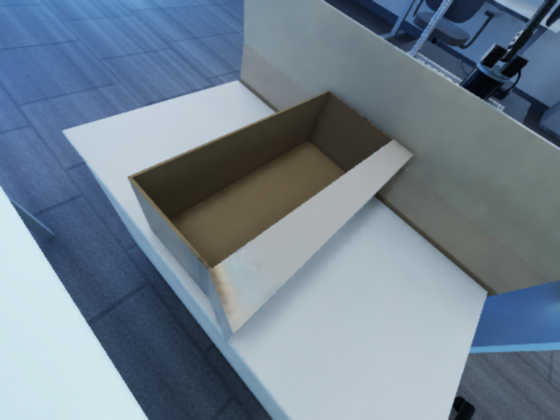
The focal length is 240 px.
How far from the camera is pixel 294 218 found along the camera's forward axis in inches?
12.70

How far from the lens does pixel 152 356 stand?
78.4cm

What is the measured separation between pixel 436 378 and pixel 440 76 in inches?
19.43

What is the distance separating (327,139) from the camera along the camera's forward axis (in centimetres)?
59.3

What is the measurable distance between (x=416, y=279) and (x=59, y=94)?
6.012 feet

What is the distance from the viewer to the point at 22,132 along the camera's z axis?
1100 millimetres

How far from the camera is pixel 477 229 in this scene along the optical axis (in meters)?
0.468

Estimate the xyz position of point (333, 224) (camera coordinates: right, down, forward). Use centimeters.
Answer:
(7.5, 2.1, 33.2)

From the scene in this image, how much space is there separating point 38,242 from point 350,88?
3.857 feet

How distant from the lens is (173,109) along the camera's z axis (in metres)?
0.584

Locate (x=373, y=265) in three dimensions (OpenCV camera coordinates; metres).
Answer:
(0.192, 0.113, 0.485)

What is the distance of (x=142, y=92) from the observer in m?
1.434

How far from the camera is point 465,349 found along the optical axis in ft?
1.431

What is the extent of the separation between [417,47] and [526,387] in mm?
1486

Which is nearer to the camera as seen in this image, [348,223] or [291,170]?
[348,223]

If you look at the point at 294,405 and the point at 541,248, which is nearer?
the point at 294,405

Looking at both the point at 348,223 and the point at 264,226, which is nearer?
the point at 264,226

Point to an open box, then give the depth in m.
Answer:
[291, 179], 0.549 m
